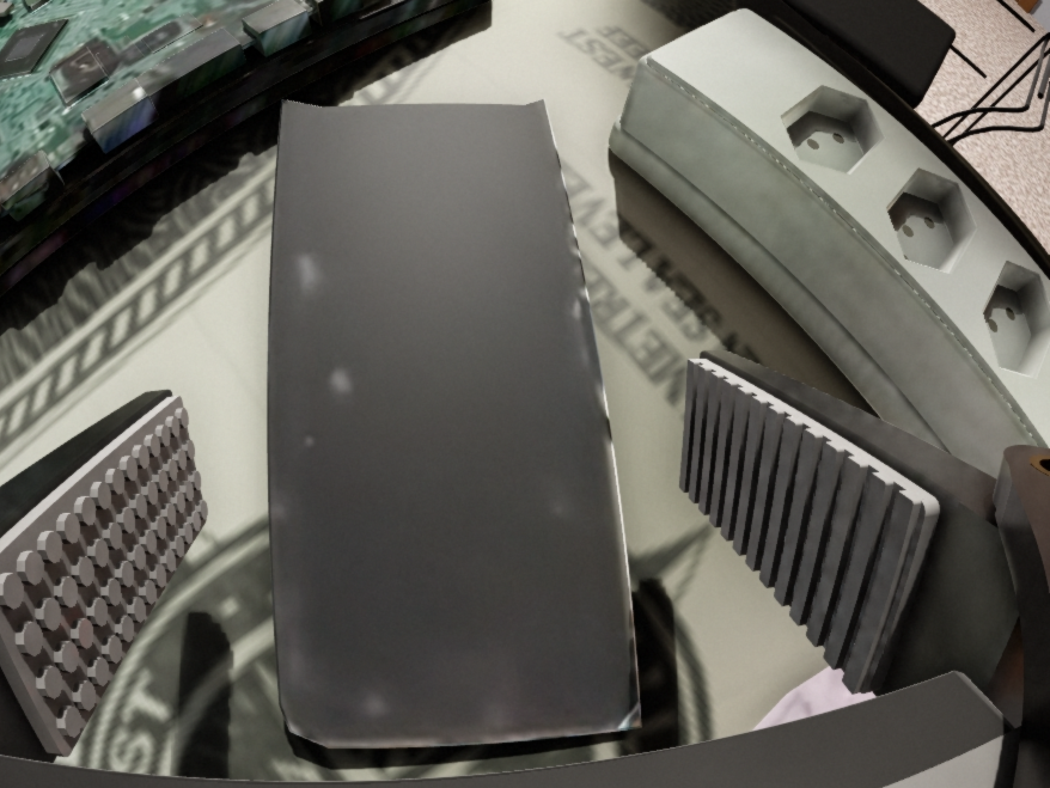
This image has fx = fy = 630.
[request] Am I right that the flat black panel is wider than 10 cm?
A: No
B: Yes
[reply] A
